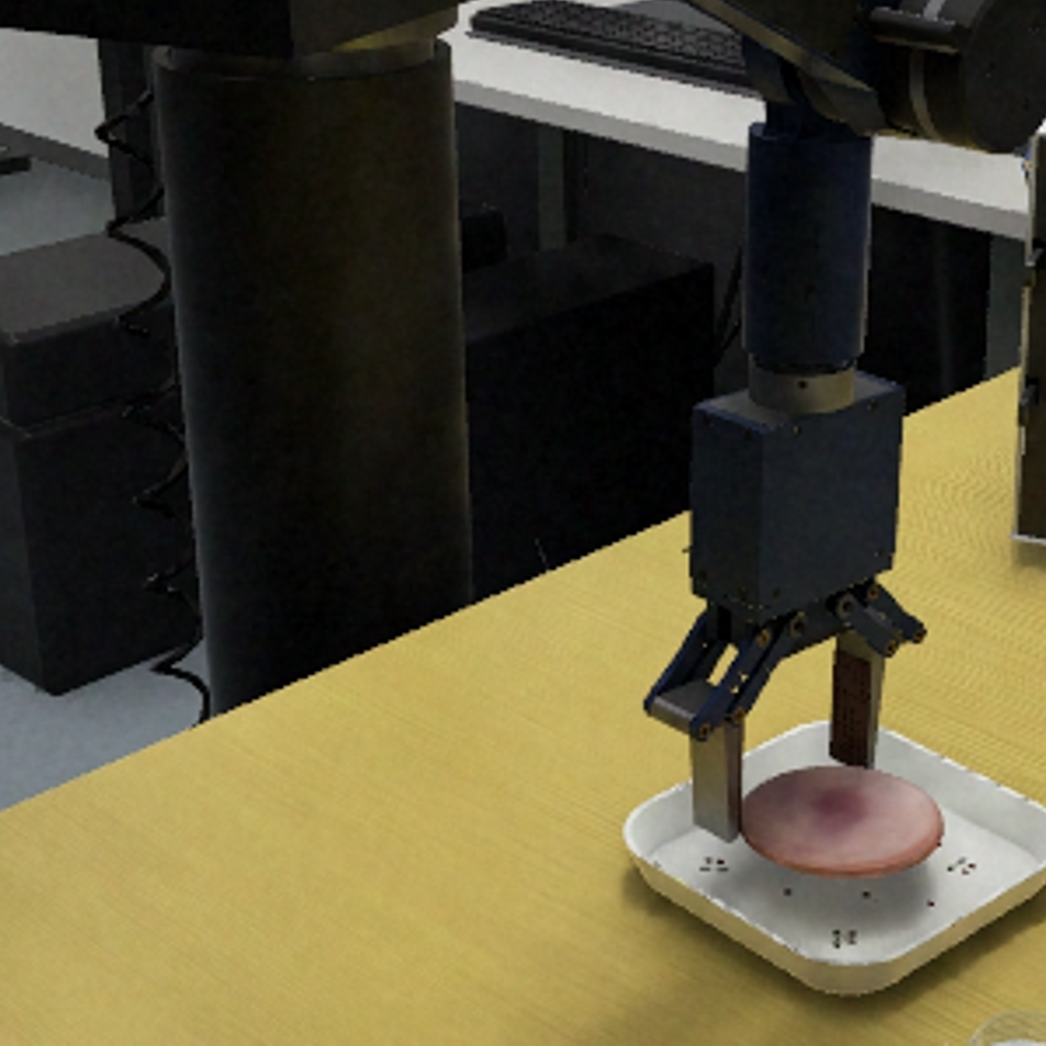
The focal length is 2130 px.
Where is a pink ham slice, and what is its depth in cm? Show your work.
Position in the image: (883, 816)
Edge pixels: (741, 822), (943, 822)
Size in the image = 943 − 741 = 202 px
Actual size ≈ 8.4 cm
Distance = focal length × actual size ÷ size in the image = 2130 × 8.4 ÷ 202 = 88.6 cm
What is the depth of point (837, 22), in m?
0.715
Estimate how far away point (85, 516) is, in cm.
239.8
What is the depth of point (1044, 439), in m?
1.172
